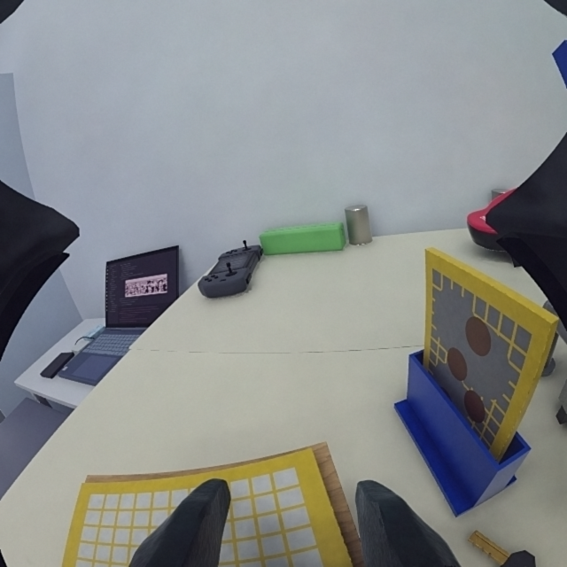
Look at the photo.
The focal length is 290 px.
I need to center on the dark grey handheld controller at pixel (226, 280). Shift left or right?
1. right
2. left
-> 2
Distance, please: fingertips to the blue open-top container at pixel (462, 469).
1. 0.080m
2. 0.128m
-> 2
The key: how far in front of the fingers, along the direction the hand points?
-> 0.014m
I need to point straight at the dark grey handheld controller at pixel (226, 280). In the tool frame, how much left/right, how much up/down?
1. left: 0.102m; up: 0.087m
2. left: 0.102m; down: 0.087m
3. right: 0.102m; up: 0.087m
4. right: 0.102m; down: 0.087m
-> 1
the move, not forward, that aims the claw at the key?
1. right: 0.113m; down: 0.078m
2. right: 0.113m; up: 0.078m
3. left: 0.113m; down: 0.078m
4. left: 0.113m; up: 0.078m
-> 1
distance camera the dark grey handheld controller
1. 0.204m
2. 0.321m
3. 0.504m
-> 3
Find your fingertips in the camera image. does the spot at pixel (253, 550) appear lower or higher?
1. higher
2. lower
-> 2
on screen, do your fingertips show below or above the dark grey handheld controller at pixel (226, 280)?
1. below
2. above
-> 1
